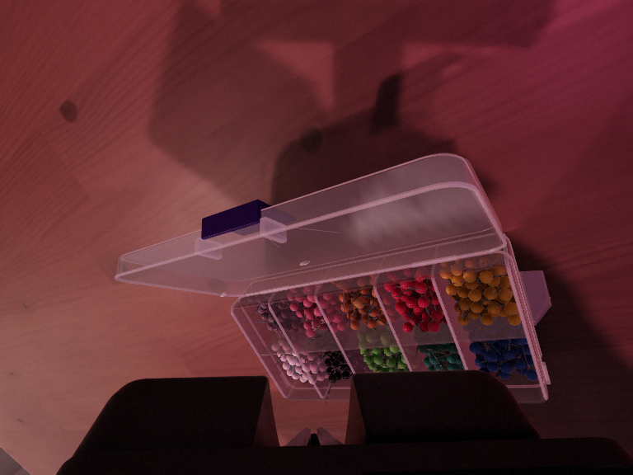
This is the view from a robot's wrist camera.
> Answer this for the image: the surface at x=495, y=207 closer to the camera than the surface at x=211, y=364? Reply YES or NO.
YES
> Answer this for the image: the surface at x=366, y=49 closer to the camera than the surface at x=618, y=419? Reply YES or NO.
YES
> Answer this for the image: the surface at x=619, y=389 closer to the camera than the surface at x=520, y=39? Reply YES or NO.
NO
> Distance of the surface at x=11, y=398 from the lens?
44.2 centimetres
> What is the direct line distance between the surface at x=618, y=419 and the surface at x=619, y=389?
1.8 centimetres
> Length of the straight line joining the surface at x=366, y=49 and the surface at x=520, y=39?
4.4 centimetres
